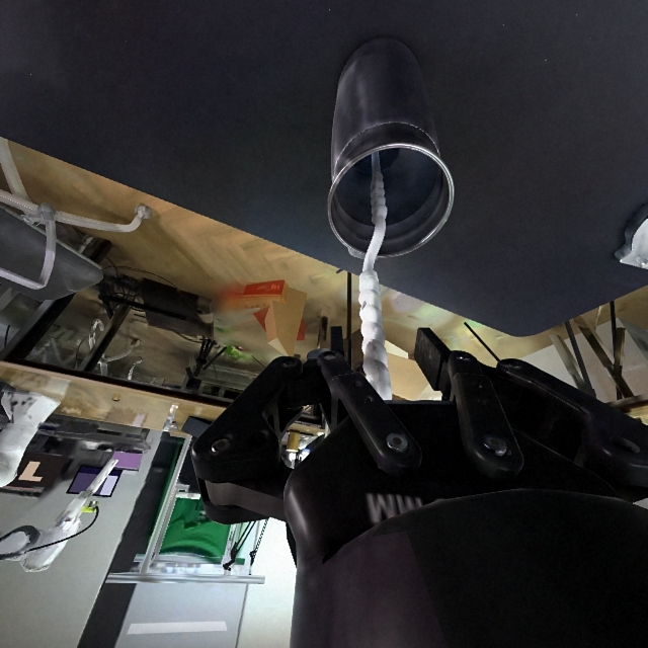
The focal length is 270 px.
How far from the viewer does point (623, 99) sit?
300 millimetres

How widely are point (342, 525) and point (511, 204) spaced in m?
0.502

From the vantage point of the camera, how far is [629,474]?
71 millimetres

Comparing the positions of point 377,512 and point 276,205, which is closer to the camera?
point 377,512

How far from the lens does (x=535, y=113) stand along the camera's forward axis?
316mm

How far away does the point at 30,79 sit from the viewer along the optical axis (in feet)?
1.075

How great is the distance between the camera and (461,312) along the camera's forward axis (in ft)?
2.063

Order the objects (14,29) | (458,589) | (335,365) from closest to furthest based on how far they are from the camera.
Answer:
(458,589) < (335,365) < (14,29)

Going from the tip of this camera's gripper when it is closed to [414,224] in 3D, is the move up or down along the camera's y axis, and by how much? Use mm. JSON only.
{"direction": "up", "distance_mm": 90}

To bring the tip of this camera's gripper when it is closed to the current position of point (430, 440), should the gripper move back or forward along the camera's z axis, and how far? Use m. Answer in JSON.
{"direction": "back", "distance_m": 0.092}

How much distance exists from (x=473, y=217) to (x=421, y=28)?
0.248 metres

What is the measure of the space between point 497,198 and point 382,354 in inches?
15.38

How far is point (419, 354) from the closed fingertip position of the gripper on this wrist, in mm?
27

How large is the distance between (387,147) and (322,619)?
18.5 centimetres

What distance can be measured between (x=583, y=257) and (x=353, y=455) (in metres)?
0.626

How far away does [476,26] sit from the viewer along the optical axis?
0.264 metres

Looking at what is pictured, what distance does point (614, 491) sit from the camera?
6.5 cm

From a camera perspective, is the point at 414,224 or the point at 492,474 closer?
the point at 492,474

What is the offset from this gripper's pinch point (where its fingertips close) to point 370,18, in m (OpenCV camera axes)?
(0.012, -0.312, 0.095)

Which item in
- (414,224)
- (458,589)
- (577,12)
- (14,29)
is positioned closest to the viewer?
(458,589)

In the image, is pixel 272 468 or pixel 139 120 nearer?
pixel 272 468

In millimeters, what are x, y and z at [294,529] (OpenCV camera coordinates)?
(-7, 46, 61)

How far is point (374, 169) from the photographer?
0.812 ft

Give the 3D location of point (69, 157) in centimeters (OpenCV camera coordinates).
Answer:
(-38.3, -25.0, 40.3)

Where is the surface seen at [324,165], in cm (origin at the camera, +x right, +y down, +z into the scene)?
(0.1, -22.7, 38.3)

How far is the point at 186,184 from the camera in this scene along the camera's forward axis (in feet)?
1.389

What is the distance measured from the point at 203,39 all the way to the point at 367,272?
323 mm
